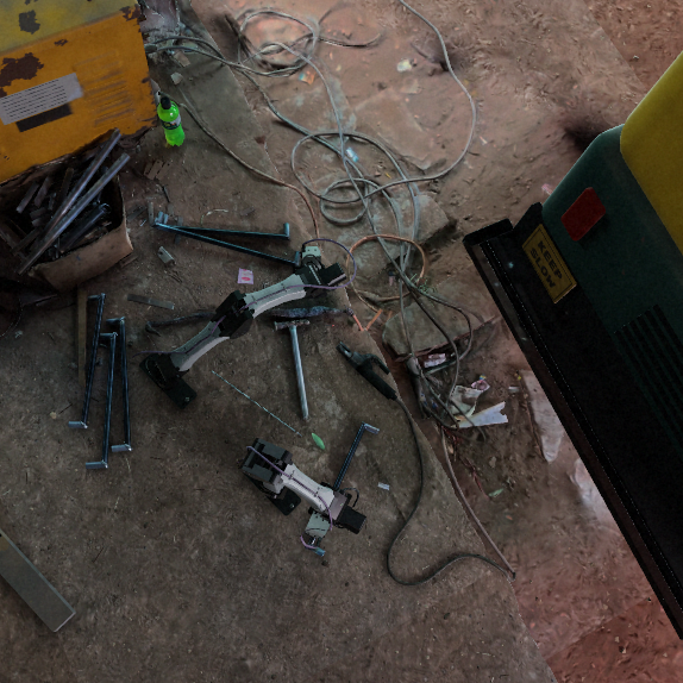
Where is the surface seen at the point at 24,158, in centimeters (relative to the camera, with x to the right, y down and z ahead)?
(-95.9, -55.1, 225.6)

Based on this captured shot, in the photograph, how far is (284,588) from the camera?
215.7 cm

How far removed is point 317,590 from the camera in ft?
7.103

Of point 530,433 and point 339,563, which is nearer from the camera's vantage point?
point 339,563

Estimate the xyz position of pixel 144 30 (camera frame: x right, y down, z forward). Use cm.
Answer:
(-65.9, -103.7, 251.8)

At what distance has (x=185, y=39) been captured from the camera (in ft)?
8.760

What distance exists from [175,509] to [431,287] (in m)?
1.185

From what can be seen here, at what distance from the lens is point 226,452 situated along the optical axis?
7.441ft

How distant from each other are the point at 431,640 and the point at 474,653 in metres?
0.132

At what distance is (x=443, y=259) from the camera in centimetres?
274.6

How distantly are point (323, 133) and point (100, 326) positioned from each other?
1.141m

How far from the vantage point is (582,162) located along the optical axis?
1.925 meters

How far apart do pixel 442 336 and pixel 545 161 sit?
0.895 meters

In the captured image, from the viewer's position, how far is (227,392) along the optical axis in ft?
7.629

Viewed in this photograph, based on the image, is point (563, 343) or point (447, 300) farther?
point (447, 300)

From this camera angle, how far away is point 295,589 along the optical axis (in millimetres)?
2159

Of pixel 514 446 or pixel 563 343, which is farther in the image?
pixel 514 446
